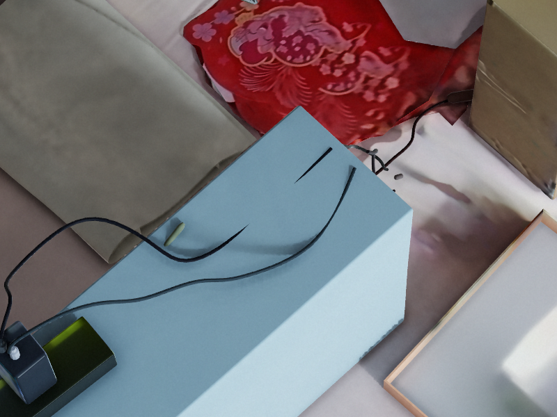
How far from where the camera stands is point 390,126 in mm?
2057

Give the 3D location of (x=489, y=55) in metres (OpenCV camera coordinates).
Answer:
(0.211, -0.154, 1.895)

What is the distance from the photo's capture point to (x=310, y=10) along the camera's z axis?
6.957 feet

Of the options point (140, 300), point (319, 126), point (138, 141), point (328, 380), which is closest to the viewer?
point (140, 300)

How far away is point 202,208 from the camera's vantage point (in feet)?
5.672

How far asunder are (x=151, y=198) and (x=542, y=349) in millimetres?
442

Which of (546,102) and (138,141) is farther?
(138,141)

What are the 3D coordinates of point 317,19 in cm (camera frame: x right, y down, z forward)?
(4.3, -21.2, 211.5)

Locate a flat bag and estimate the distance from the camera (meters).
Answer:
[82,113], 2.070 meters

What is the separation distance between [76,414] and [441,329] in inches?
18.23

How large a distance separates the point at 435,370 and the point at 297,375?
0.602 ft

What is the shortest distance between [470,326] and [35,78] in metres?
0.553

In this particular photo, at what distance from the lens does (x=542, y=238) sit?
1.993 m

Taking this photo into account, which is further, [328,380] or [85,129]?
[85,129]

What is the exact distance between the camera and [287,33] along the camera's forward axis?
6.915 ft

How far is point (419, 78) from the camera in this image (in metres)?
2.080

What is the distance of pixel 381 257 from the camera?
1750 mm

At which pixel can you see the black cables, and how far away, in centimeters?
[11,347], 155.2 centimeters

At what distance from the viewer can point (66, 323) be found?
1684 millimetres
